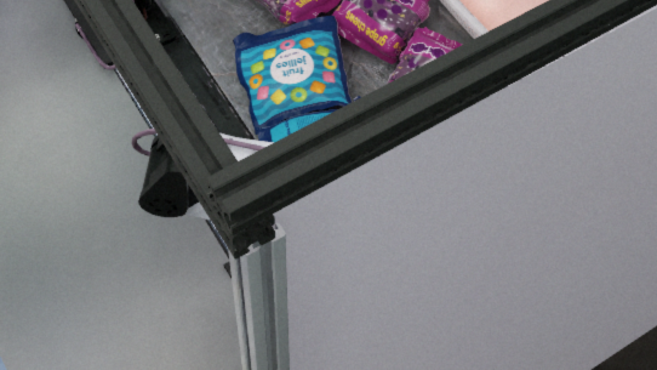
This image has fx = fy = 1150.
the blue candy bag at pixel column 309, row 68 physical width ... 0.18 metres
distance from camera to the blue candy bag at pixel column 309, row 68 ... 1.91 metres
